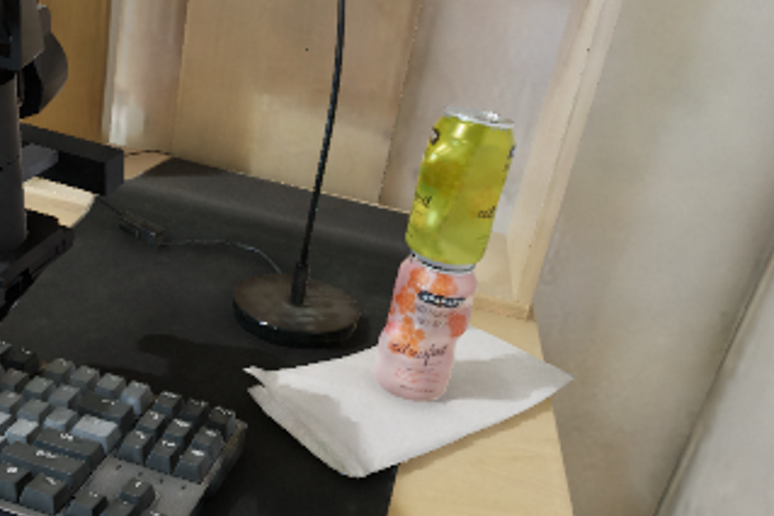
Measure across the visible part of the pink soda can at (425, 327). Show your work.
Real size ≈ 5.9 cm
Edges: (388, 317), (458, 337)
Apparent size = √((458 − 388)² + (337 − 317)²) = 73 px
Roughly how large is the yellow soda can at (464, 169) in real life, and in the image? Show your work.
Real size ≈ 12.6 cm
Edges: (436, 266), (481, 111)
Apparent size = √((481 − 436)² + (266 − 111)²) = 161 px
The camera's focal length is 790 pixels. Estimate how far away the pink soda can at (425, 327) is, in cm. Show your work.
Depth = focal length × real size ÷ apparent size = 790 × 5.9 ÷ 73 = 63.8 cm
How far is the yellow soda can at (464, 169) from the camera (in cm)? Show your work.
Depth = focal length × real size ÷ apparent size = 790 × 12.6 ÷ 161 = 61.8 cm
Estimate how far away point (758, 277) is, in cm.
112.4
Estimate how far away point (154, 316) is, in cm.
71.7
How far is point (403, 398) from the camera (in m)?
0.654
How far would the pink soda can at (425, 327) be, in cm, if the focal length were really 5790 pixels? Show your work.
Depth = focal length × real size ÷ apparent size = 5790 × 5.9 ÷ 73 = 468.0 cm
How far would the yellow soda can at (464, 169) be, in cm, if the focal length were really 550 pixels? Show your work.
Depth = focal length × real size ÷ apparent size = 550 × 12.6 ÷ 161 = 43.0 cm
